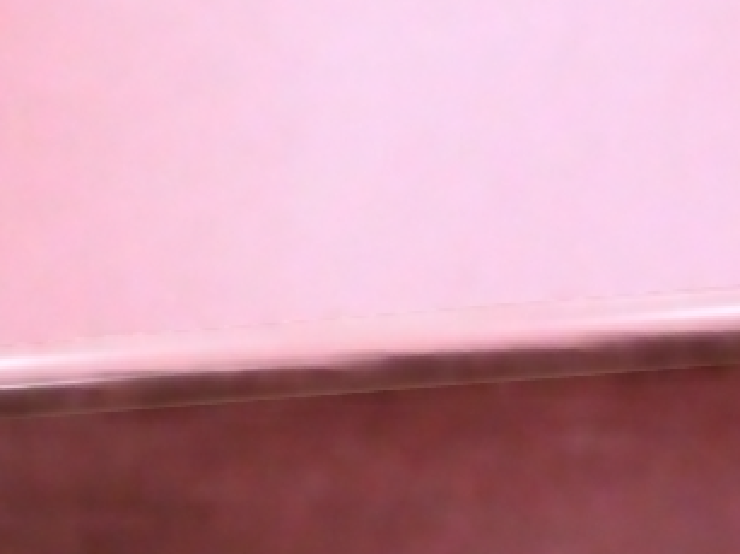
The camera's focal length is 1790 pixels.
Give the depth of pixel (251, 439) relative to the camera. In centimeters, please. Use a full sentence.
In camera coordinates, pixel (251, 439) has a depth of 14.0 cm.
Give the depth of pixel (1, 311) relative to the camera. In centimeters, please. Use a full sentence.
In camera coordinates, pixel (1, 311) has a depth of 26.5 cm.
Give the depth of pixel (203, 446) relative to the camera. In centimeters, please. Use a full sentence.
In camera coordinates, pixel (203, 446) has a depth of 14.1 cm.
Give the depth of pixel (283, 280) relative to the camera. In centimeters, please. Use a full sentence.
In camera coordinates, pixel (283, 280) has a depth of 26.1 cm.
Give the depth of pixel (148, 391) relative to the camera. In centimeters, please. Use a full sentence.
In camera coordinates, pixel (148, 391) has a depth of 12.9 cm.
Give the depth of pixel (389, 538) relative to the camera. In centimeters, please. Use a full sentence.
In camera coordinates, pixel (389, 538) has a depth of 15.4 cm.
